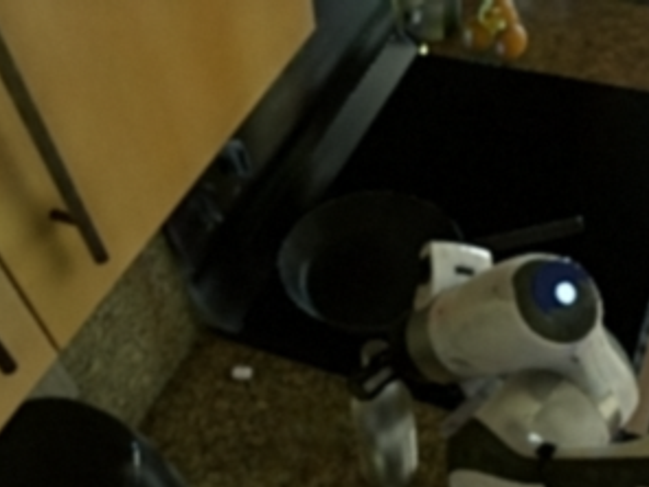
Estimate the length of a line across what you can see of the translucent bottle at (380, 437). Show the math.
Physical span ≈ 7.3 cm
Edges: (357, 441), (414, 432)
Span in pixels = √((414 − 357)² + (441 − 432)²) = 58 px
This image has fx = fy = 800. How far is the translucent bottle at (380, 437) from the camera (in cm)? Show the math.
Depth = focal length × physical span / span in pixels = 800 × 7.3 / 58 = 100.7 cm
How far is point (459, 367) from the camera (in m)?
0.690
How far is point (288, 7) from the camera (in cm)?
69.2
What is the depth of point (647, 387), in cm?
217.2
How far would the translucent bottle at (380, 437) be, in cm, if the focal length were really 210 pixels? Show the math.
Depth = focal length × physical span / span in pixels = 210 × 7.3 / 58 = 26.4 cm
